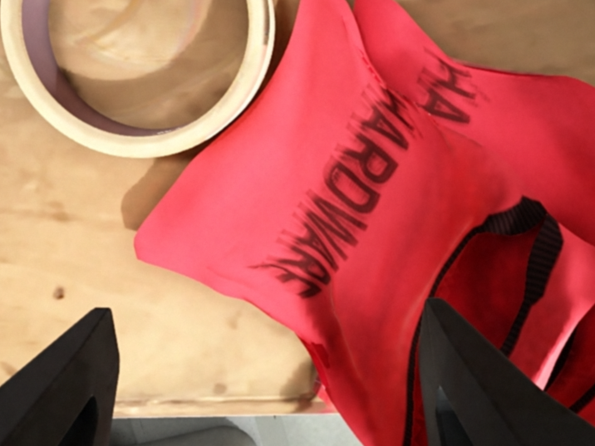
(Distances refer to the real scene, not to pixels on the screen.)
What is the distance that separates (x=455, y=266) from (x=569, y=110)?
58 mm

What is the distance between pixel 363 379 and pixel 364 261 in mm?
45

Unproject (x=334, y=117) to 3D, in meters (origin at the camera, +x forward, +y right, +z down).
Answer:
(0.238, 0.013, -0.037)

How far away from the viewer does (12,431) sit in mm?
81

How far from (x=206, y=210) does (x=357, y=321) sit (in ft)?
0.220

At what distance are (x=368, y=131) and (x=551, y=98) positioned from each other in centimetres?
5.9

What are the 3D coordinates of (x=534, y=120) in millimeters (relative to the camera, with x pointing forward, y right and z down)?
(215, 74, -32)

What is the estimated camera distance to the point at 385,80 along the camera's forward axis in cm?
23.9

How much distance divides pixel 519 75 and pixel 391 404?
0.117 m

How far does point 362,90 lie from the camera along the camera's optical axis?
0.230 metres

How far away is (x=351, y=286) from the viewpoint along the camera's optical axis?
241 mm

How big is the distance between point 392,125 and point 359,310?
0.065 meters

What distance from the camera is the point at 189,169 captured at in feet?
0.836

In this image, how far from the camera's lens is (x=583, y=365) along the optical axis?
0.748 feet

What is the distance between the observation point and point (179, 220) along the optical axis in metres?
0.256

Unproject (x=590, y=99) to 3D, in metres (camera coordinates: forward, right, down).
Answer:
(0.201, 0.086, -0.037)

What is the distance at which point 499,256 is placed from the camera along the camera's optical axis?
0.656ft

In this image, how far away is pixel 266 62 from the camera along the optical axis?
0.786 feet
